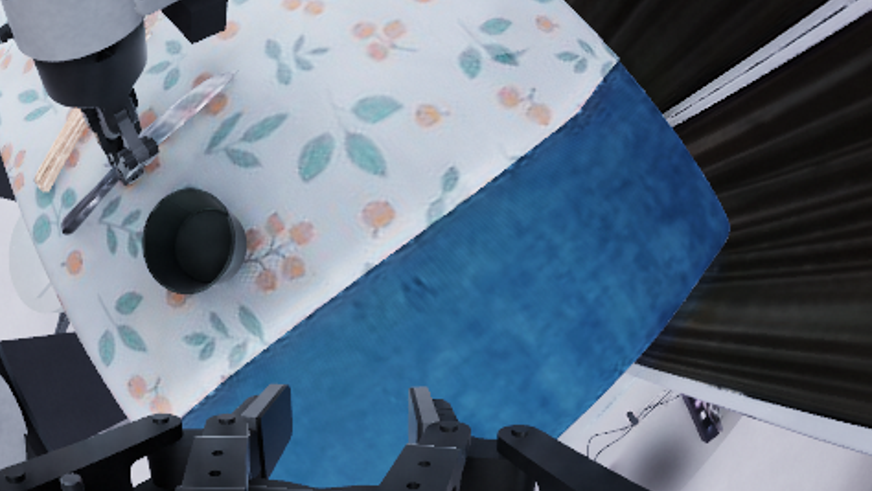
What's the depth to the knife at (201, 96)?
A. 1.251 m
B. 0.636 m
C. 2.461 m
D. 0.324 m
D
Quick one: lateral offset from the jaws to the knife at (201, 96)?
A. 0.142 m to the left
B. 0.142 m to the right
A
gripper pushed 0.5 m where it points... still short of pixel (379, 144)?
A. Yes
B. No
B
So is the dark cup at (203, 232) left of the fingers, or right of them?
A. right
B. left
B
Aligning with pixel (379, 144). Lateral correction? Vertical correction?
A. 0.008 m to the right, 0.148 m up
B. 0.008 m to the right, 0.148 m down
A
Distance of the dark cup at (203, 232) from the lens?
A. 0.610 m
B. 1.139 m
C. 0.326 m
D. 2.129 m
C
to point at pixel (550, 194) how must the gripper move in left right and up down
A. 0.154 m to the right, 0.108 m up
B. 0.154 m to the right, 0.108 m down
C. 0.154 m to the left, 0.108 m down
D. 0.154 m to the left, 0.108 m up
A
